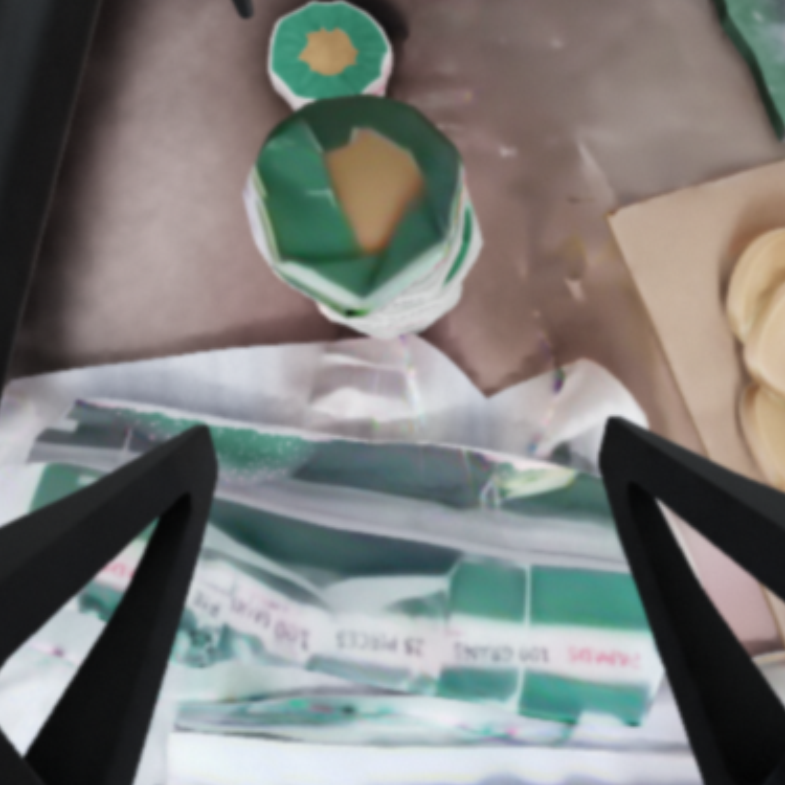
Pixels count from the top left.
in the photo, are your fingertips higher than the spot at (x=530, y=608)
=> Yes.
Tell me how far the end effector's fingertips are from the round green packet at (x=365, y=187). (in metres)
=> The gap from the gripper tips to the round green packet at (x=365, y=187) is around 0.136 m.
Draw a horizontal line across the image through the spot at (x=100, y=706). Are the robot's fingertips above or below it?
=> In the image, the robot's fingertips are above the spot at (x=100, y=706).
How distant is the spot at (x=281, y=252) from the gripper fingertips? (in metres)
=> The separation between the fingertips and the spot at (x=281, y=252) measures 0.123 m.
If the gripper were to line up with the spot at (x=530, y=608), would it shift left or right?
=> The side of the gripper that the spot at (x=530, y=608) is on is the right.
